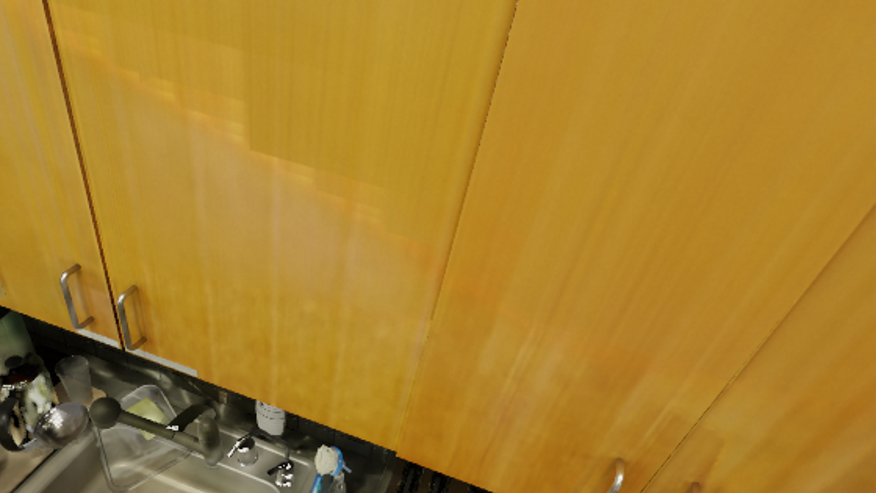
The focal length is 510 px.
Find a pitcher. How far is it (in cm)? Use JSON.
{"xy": [11, 377], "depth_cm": 103.0}
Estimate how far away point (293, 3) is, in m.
0.442
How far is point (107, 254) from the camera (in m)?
0.692
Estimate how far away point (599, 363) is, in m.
0.539
